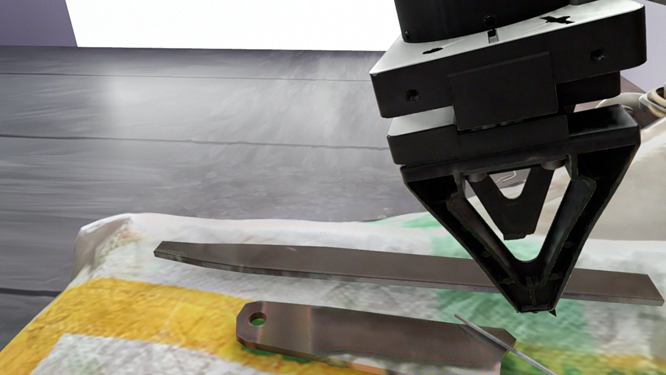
The depth of the short flat metal bar near 334,336 is 24 cm.
The picture puts the long flat file near 327,264 at a depth of 28 cm.
Of the surface at 584,10 and the surface at 389,272, the more distant from the viewpoint is the surface at 389,272.
The surface at 160,219 appears at a camera distance of 34 cm.
Checking the surface at 536,121 against the surface at 295,285, the one with less depth is the surface at 536,121.
The surface at 500,73 is at a depth of 11 cm.
The picture puts the surface at 204,225 at a depth of 33 cm.
